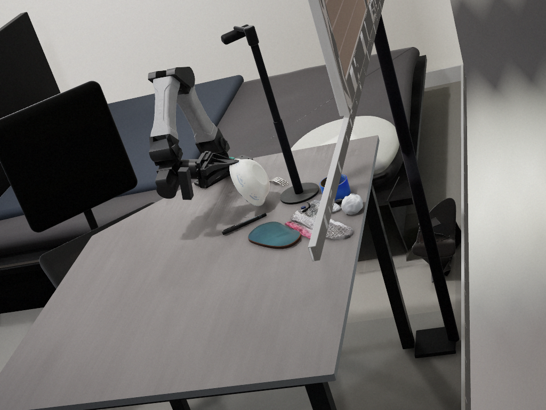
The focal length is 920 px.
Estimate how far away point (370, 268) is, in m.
3.63
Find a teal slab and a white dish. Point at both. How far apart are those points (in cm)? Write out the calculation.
Teal slab: at (265, 231), depth ≈ 249.9 cm
White dish: at (253, 186), depth ≈ 259.7 cm
Difference across the image ≈ 13.0 cm
Depth difference = 259.7 − 249.9 = 9.8 cm
Total distance = √(difference across the image² + depth difference²) = √(13.0² + 9.8²) = 16.3 cm
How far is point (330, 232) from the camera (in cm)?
239.0
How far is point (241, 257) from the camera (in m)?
2.43
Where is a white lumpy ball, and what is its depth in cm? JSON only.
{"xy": [352, 206], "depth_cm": 244.8}
